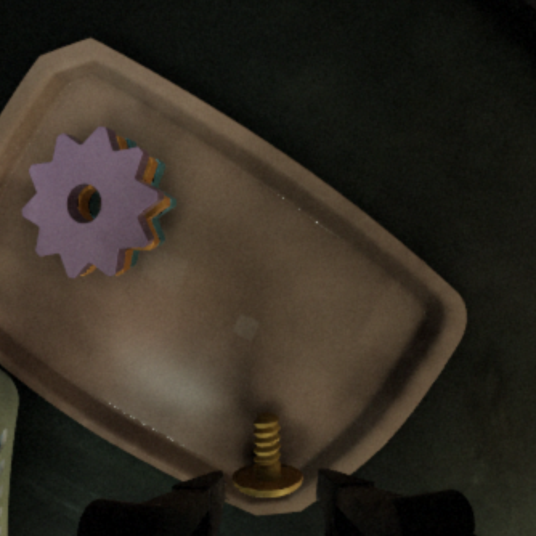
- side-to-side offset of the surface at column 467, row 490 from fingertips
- right: 0.131 m
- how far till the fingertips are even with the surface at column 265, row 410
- 0.024 m
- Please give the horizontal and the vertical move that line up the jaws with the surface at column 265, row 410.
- left: 0.001 m / up: 0.027 m
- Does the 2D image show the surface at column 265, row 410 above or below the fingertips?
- above
